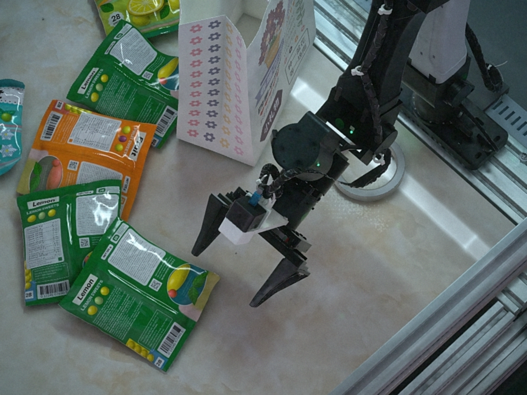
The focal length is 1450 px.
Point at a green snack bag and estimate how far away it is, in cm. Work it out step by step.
Position in the image: (137, 295)
Endpoints: (87, 259), (194, 325)
Apparent size = √((194 - 87)² + (325 - 259)²) = 126 px
Real size ≈ 15.9 cm
Distance = focal length · real size / apparent size = 1450 · 15.9 / 126 = 183.0 cm
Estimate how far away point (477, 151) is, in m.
1.891
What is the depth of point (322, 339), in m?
1.807
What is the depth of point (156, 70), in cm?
195.9
